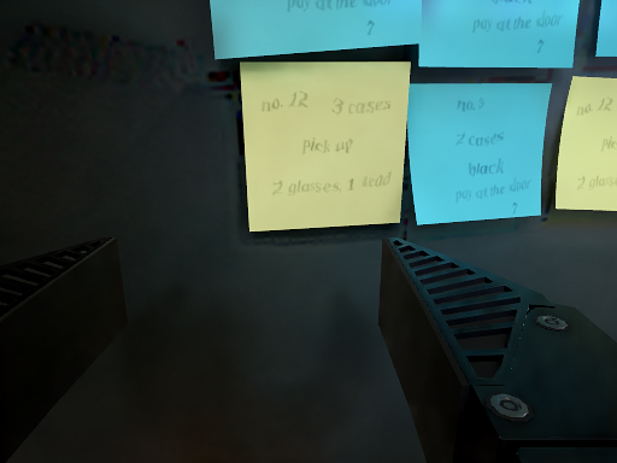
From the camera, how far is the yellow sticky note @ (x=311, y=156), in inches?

Looks like 7.8 in.

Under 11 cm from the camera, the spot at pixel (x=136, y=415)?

no

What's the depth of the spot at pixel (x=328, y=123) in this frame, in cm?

The camera is 19.4 cm from the spot at pixel (x=328, y=123).

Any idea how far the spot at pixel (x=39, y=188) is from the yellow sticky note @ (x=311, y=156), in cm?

The distance is about 12.1 cm.

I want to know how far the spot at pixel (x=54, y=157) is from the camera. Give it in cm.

18.3 cm or so.

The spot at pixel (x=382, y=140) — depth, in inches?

The camera is 7.9 in from the spot at pixel (x=382, y=140).

